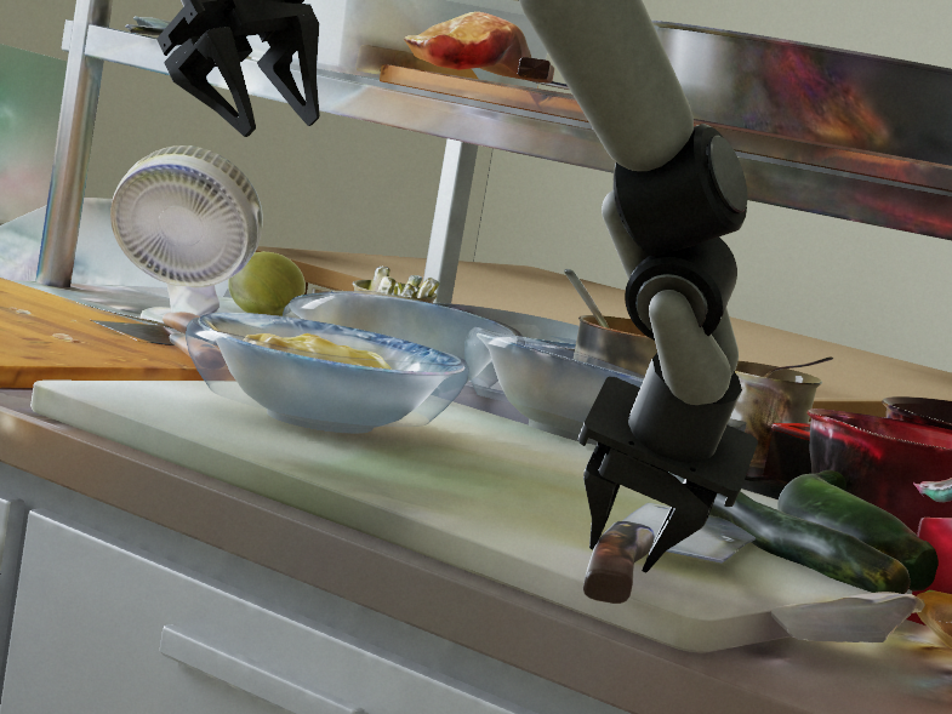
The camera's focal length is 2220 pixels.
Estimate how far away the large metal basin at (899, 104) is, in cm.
180.4
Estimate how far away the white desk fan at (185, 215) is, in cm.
232.4
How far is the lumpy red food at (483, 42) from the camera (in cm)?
213.9
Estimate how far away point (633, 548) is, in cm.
138.9
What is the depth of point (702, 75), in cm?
185.0
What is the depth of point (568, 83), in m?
1.225
